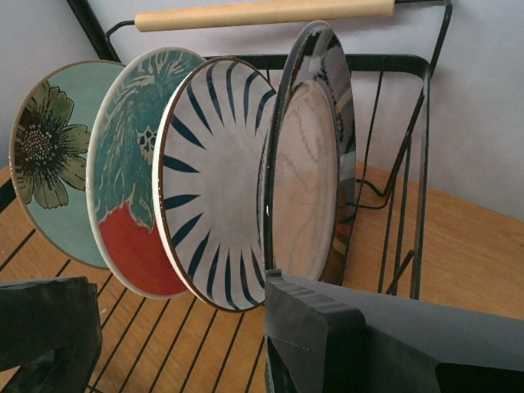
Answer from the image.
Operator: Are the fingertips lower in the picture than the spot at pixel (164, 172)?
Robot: Yes.
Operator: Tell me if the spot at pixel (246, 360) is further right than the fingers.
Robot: yes
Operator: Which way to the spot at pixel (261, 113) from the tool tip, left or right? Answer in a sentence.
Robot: Aligning the TCP with the spot at pixel (261, 113) requires a shift to the right.
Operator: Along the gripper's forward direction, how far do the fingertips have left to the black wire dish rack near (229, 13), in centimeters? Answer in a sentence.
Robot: The forward distance from the fingertips along the gripper's axis to the black wire dish rack near (229, 13) is 25.6 centimeters.
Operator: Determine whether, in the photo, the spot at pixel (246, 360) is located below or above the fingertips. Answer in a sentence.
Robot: The spot at pixel (246, 360) appears below the fingertips in the photo.
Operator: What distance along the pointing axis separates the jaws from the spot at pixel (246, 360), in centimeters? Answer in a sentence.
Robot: The forward distance from the fingertips along the gripper's axis to the spot at pixel (246, 360) is 18.1 centimeters.
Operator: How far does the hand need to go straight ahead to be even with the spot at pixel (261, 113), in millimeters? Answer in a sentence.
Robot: The remaining forward travel before the fingers are even with the spot at pixel (261, 113) is 245 millimeters.
